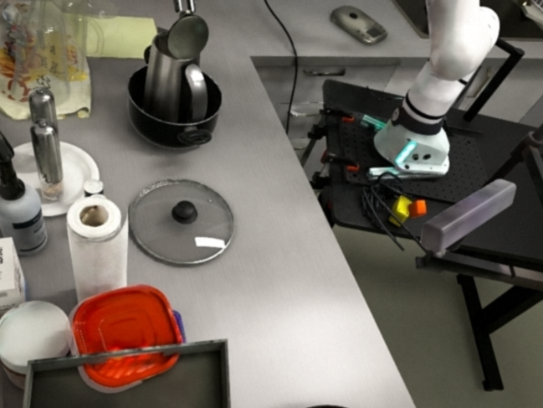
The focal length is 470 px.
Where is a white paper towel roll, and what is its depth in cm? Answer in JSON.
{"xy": [97, 219], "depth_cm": 78.8}
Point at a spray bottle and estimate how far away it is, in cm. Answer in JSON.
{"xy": [11, 211], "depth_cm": 86.7}
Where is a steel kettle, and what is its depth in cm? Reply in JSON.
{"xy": [184, 42], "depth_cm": 105.4}
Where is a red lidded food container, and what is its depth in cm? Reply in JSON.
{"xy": [99, 387], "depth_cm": 69.7}
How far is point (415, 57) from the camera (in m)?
1.80
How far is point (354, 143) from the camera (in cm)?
136.8
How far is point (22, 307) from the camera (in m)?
0.79
